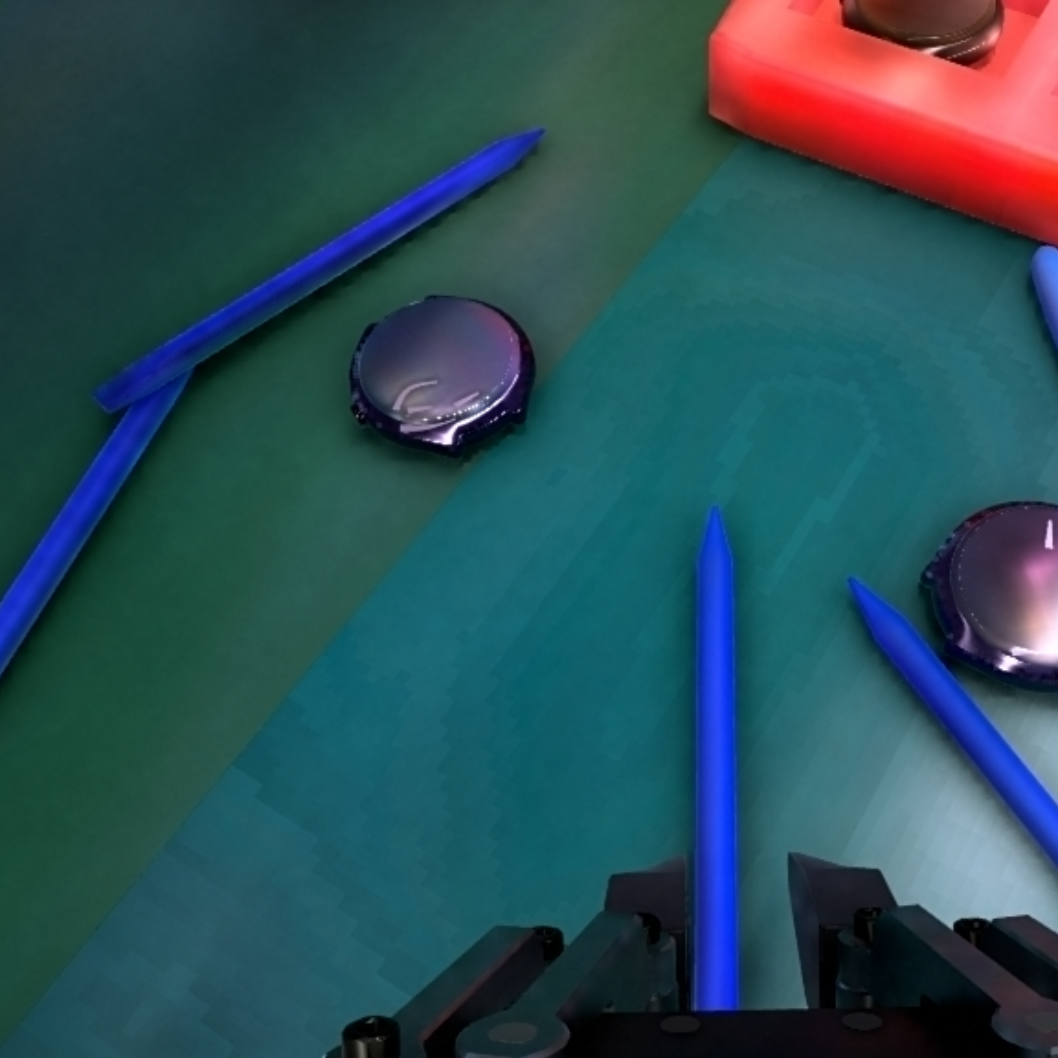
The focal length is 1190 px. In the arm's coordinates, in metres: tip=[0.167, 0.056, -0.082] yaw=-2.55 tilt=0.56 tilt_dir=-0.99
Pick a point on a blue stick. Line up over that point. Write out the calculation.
Blue stick: at (120, 460)
Where the gripper would land: (735, 892)
Offset right in the image ≈ -0.148 m
Offset up in the image ≈ 0.109 m
Image right, in the arm's axes = (cos(yaw), sin(yaw)) = (cos(-2.55), sin(-2.55)) = (-0.830, -0.558)
Image up, in the arm's axes = (-sin(yaw), cos(yaw)) = (0.558, -0.830)
Move = offset right × image right + offset up × image up = -0.148 × (-0.830, -0.558) + 0.109 × (0.558, -0.830) = (0.184, -0.008) m
New position = tip + move = (0.167, 0.056) + (0.184, -0.008) = (0.351, 0.048) m
Distance to move = √(0.184² + (-0.008)²) = 0.184 m
Lined up already (within 0.02 m)? 0.184 ≥ 0.02, so no
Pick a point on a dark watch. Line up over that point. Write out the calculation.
Dark watch: at (1051, 621)
Where the gripper would land: (735, 892)
Offset right in the image ≈ 0.072 m
Offset up in the image ≈ 0.055 m
Image right, in the arm's axes = (cos(yaw), sin(yaw)) = (cos(-2.55), sin(-2.55)) = (-0.830, -0.558)
Image up, in the arm's axes = (-sin(yaw), cos(yaw)) = (0.558, -0.830)
Move = offset right × image right + offset up × image up = 0.072 × (-0.830, -0.558) + 0.055 × (0.558, -0.830) = (-0.029, -0.086) m
New position = tip + move = (0.167, 0.056) + (-0.029, -0.086) = (0.138, -0.030) m
Distance to move = √((-0.029)² + (-0.086)²) = 0.091 m
Lined up already (within 0.02 m)? 0.091 ≥ 0.02, so no
